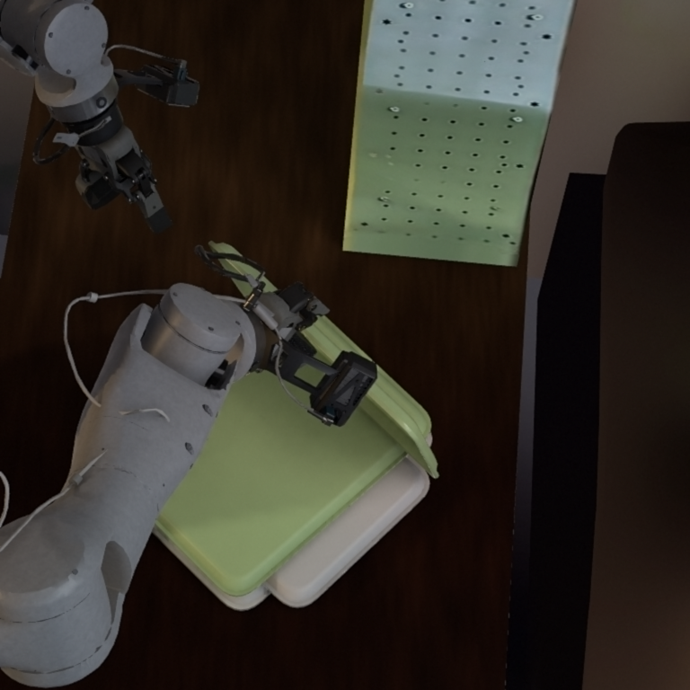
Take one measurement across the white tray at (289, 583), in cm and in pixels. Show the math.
Real size ≈ 4.8 cm
Edges: (335, 518), (365, 552)
Apparent size = √((365 - 335)² + (552 - 518)²) = 45 px
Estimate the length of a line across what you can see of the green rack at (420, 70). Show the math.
Real size ≈ 19.9 cm
Edges: (354, 116), (546, 133)
Apparent size = √((546 - 354)² + (133 - 116)²) = 193 px
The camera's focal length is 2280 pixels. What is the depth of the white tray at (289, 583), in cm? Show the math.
Depth = focal length · real size / apparent size = 2280 · 4.8 / 45 = 243.2 cm
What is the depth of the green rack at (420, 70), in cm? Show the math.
Depth = focal length · real size / apparent size = 2280 · 19.9 / 193 = 235.1 cm
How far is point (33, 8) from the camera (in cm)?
223.5
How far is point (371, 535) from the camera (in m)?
2.428
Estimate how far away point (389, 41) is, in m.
2.235
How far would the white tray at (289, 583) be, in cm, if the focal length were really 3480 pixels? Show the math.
Depth = focal length · real size / apparent size = 3480 · 4.8 / 45 = 371.2 cm
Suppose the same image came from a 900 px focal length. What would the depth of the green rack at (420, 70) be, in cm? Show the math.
Depth = focal length · real size / apparent size = 900 · 19.9 / 193 = 92.8 cm
